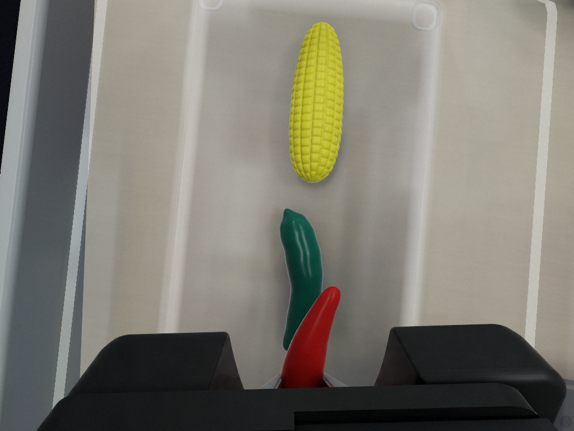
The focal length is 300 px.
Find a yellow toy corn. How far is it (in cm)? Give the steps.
Position in the image: (322, 105)
Edges: (311, 182), (323, 21)
Apparent size = sqrt((323 - 311)**2 + (182 - 21)**2) = 161 px
Physical size ~ 9.0 cm
Distance from the camera = focal length * physical size / apparent size = 300 * 9.0 / 161 = 16.8 cm
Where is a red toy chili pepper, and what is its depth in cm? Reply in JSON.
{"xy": [310, 351], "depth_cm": 12.4}
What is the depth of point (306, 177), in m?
0.167
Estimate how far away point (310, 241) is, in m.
0.168
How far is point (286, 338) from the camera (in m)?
0.175
